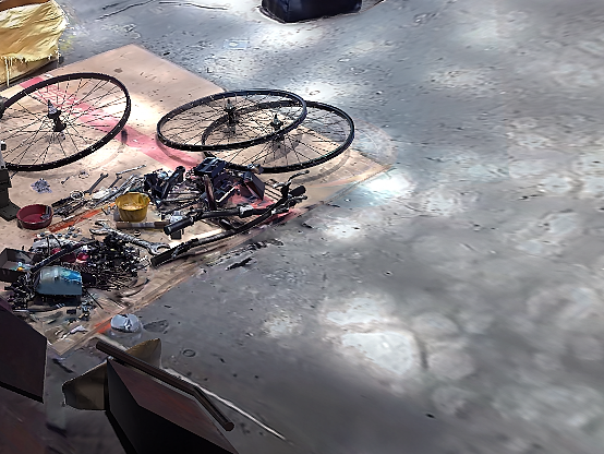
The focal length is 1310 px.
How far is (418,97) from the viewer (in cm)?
532.5

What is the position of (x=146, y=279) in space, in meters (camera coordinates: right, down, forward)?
(-0.493, 0.168, 4.157)

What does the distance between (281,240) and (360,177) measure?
505mm

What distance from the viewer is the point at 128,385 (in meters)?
3.398

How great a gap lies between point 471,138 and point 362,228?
804 millimetres

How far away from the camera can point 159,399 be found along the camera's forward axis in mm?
3355

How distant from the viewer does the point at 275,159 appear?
15.878ft

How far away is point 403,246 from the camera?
4374mm

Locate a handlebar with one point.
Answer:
(174, 227)

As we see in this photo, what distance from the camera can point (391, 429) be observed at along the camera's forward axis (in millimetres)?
3589

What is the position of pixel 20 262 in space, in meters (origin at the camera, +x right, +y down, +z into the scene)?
(-0.900, 0.113, 4.177)

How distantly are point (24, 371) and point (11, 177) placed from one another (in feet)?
3.776

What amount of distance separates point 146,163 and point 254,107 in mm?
548

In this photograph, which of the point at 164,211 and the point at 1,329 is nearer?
the point at 1,329

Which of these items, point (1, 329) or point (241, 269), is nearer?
point (1, 329)

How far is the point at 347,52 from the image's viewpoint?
5697 millimetres

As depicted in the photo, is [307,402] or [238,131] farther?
[238,131]

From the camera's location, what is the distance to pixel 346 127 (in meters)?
5.094

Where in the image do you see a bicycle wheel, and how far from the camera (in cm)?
(85, 75), 507.1 cm
